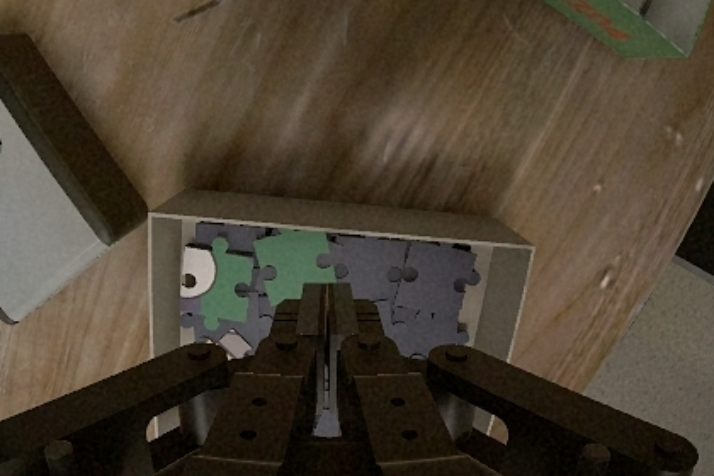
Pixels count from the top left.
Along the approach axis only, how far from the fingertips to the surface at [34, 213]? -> Roughly 6.3 cm
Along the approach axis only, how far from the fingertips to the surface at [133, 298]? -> Roughly 10.3 cm
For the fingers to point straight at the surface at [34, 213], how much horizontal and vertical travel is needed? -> Left: 12.5 cm, up: 1.7 cm
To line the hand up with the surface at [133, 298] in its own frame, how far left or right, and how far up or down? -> Left: 9.8 cm, down: 3.7 cm
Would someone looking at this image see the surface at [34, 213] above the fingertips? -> Yes
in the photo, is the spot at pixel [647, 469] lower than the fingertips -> Yes
